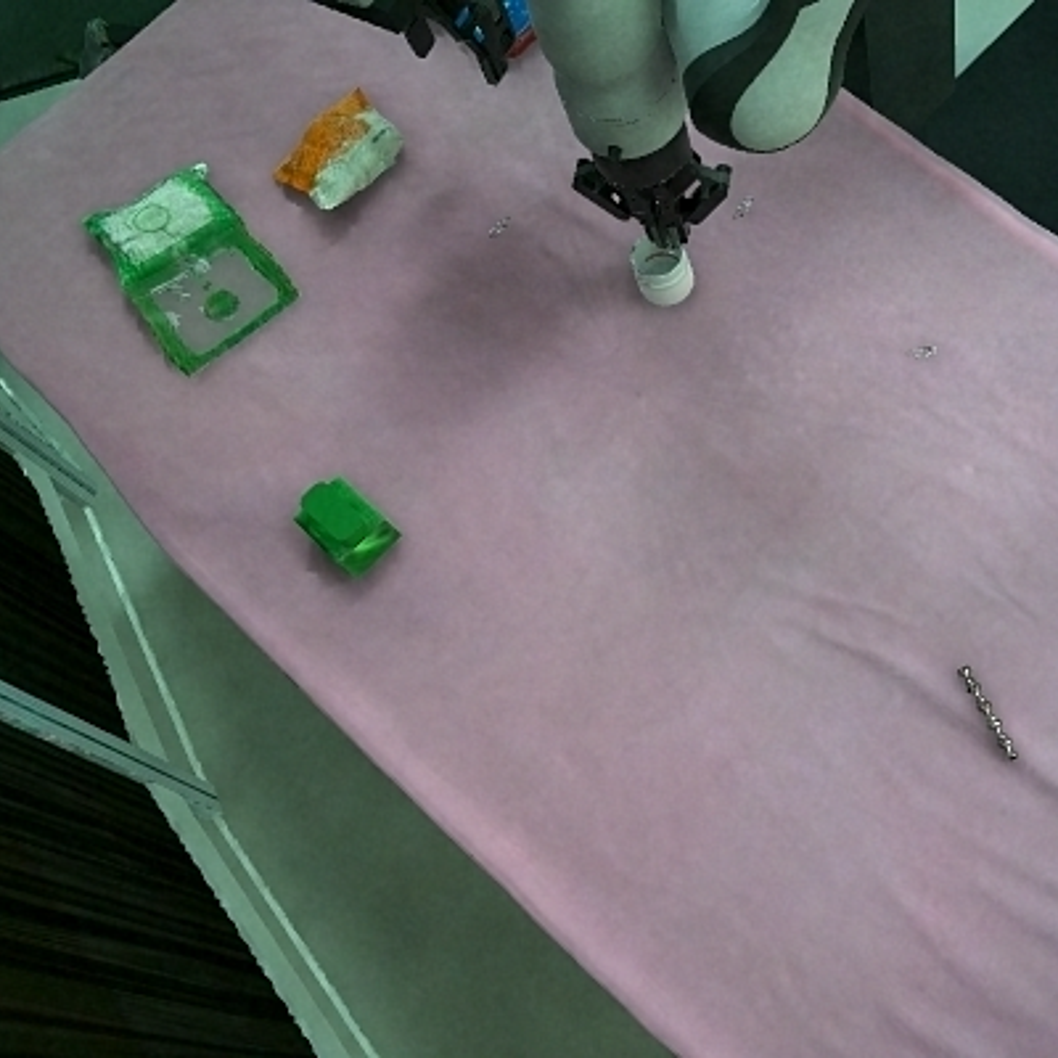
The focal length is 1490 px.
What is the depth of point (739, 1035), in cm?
108.0
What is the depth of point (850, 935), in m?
1.096
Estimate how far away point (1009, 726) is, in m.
1.138
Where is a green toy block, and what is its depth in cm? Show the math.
Position in the image: (345, 530)
Opposite edges: (309, 488), (379, 557)
Apparent size = sqrt((379 - 309)**2 + (557 - 488)**2) = 98 px
Real size ~ 8.1 cm
Depth = focal length * real size / apparent size = 1490 * 8.1 / 98 = 123.2 cm
